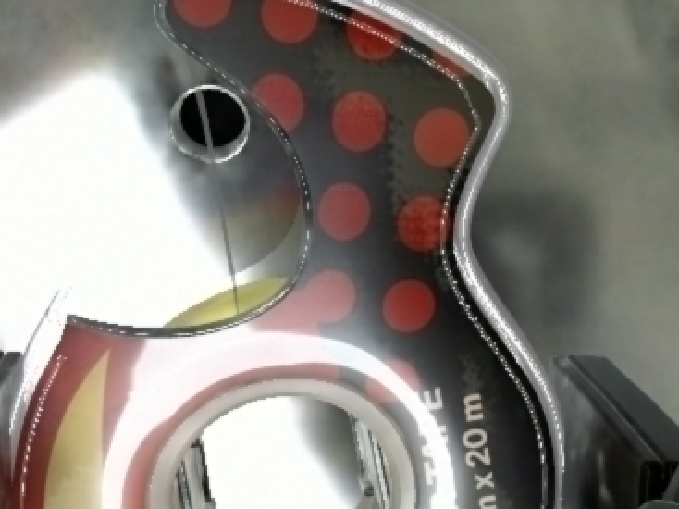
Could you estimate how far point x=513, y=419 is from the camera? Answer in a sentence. Point x=513, y=419 sits 142 millimetres from the camera.
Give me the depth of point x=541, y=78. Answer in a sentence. The camera is separated from point x=541, y=78 by 175 millimetres.
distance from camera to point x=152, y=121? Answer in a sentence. In this image, the depth of point x=152, y=121 is roughly 172 millimetres.
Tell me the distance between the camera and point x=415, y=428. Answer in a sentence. By my estimate, point x=415, y=428 is 142 millimetres from the camera.
